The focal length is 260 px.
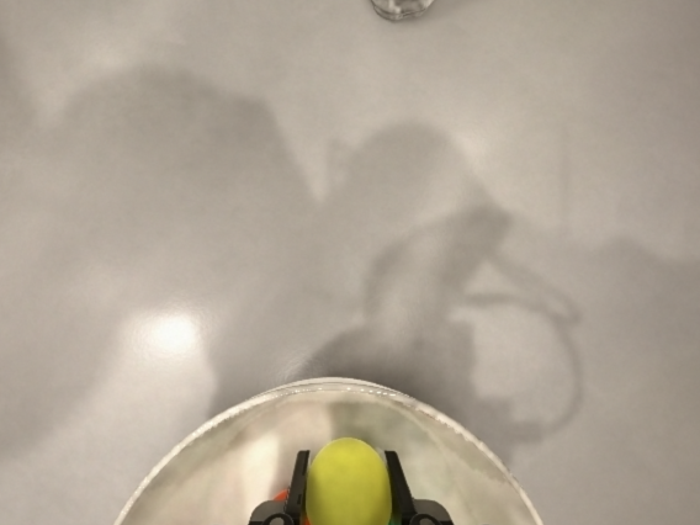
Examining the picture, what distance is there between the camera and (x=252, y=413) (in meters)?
0.136

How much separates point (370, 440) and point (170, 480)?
0.343 ft

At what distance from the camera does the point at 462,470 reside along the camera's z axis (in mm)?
135

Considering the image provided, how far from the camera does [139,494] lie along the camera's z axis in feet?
0.299

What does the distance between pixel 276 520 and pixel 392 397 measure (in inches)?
2.25

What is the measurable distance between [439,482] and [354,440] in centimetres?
6.3

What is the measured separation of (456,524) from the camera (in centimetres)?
14.2

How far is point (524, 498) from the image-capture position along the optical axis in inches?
3.98

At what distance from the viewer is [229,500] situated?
0.143 metres

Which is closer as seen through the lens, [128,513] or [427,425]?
[128,513]

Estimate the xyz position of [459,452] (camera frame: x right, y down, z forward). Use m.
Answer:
(0.052, 0.099, 0.130)

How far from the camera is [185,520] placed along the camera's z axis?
0.414 feet

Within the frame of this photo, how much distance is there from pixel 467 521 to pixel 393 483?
6.4cm

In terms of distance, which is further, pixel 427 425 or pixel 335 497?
pixel 427 425

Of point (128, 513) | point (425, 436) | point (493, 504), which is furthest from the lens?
point (425, 436)

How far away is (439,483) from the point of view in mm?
148

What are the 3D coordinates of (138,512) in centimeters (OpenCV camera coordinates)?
(-8.2, 10.1, 9.7)
